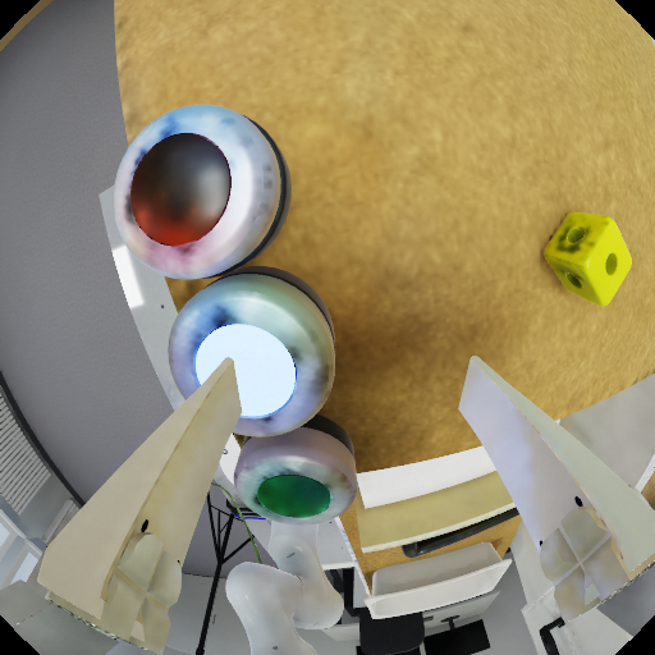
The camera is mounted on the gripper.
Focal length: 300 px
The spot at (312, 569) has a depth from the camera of 0.440 m.
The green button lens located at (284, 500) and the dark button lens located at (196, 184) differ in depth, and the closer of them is the dark button lens.
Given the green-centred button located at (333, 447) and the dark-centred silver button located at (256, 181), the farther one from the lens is the green-centred button.
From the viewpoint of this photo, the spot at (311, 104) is 0.107 m away.
